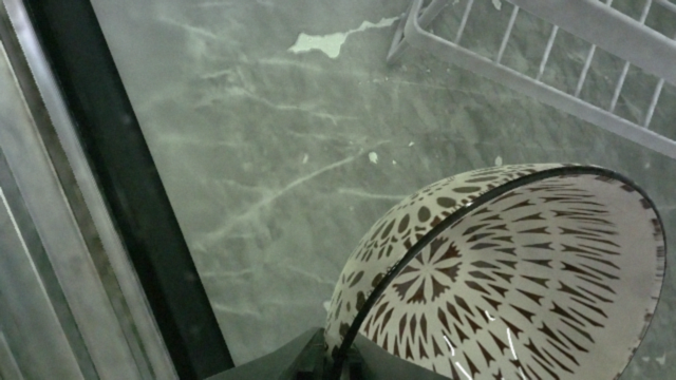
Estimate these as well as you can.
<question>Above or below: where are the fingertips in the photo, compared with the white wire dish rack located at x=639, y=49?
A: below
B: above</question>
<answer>A</answer>
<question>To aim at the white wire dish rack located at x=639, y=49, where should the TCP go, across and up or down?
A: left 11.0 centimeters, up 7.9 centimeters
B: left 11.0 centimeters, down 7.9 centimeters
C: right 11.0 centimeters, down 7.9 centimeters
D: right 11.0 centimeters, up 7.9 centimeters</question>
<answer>D</answer>
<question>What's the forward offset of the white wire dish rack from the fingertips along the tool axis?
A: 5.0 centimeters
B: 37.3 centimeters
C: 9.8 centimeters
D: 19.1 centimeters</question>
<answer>A</answer>
